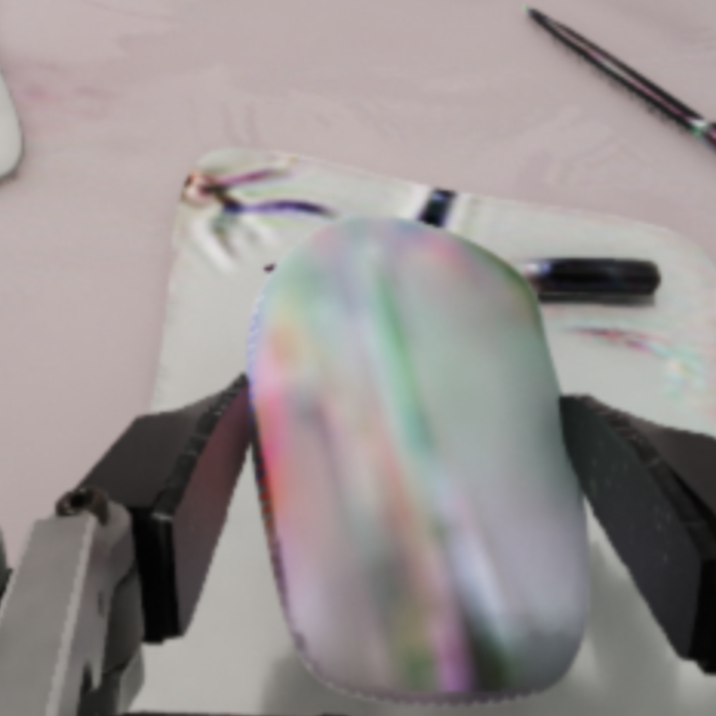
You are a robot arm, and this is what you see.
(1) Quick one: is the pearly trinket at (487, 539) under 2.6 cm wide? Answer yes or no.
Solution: no
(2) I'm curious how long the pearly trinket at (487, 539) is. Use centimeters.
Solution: approximately 9.4 cm
